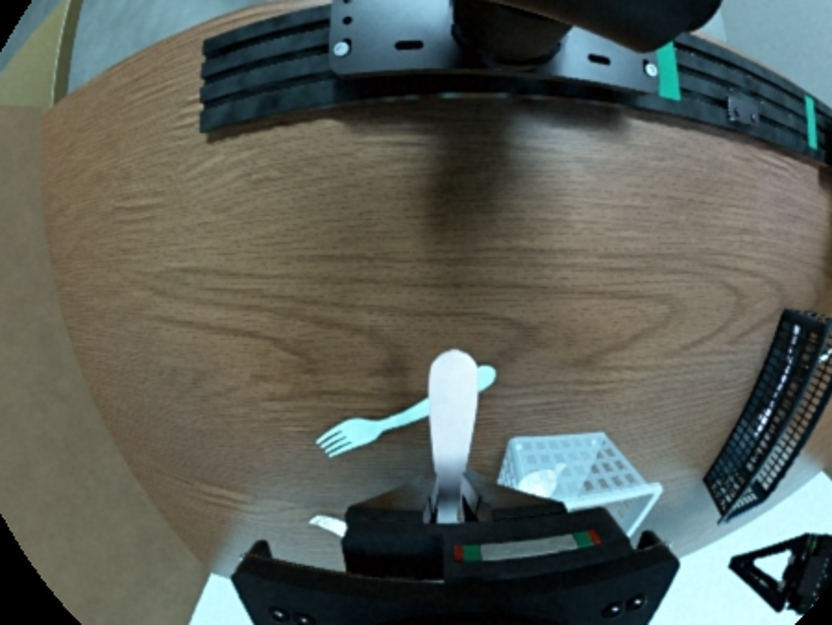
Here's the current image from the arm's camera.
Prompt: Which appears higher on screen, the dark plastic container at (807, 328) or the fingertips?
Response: The dark plastic container at (807, 328) is higher in the camera image.

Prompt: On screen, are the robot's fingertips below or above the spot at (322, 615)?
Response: In the picture, the robot's fingertips are above the spot at (322, 615).

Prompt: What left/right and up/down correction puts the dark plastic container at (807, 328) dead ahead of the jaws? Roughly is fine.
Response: You'd go 39cm right and 5cm up.

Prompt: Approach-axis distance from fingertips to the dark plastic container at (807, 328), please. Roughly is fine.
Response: The dark plastic container at (807, 328): 6cm.

